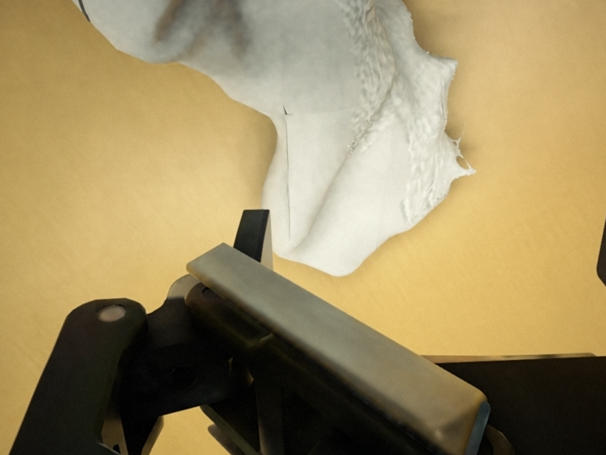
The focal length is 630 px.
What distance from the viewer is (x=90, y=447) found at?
8.5 centimetres

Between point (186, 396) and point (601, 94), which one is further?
point (601, 94)

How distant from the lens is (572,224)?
0.307 metres

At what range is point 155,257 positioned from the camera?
31.2cm

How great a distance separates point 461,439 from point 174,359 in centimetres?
5.9

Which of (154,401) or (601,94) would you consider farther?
(601,94)

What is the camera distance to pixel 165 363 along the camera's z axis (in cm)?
11.4

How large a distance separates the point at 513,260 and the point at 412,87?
12.2 cm

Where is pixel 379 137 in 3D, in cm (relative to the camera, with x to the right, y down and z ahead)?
(2.9, -3.5, 24.3)

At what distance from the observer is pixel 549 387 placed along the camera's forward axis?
0.312 feet

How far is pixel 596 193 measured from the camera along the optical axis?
300mm

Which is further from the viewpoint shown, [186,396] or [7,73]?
[7,73]

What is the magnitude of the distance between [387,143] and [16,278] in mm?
198

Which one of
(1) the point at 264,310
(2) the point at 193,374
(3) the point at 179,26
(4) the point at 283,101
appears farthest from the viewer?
(4) the point at 283,101

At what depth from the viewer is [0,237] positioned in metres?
0.306

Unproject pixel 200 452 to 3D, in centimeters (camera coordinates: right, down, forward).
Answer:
(-5.9, 13.1, 36.8)

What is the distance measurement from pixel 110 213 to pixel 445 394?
0.248 metres

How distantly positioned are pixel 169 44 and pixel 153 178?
0.128m

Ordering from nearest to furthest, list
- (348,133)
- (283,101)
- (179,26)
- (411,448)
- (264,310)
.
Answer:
(411,448)
(264,310)
(179,26)
(283,101)
(348,133)

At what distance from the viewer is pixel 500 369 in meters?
0.100

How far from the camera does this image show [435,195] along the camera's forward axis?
11.19 inches

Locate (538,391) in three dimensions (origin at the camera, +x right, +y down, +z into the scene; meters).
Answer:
(0.035, 0.025, 0.094)

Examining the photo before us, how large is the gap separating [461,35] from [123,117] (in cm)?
15.1
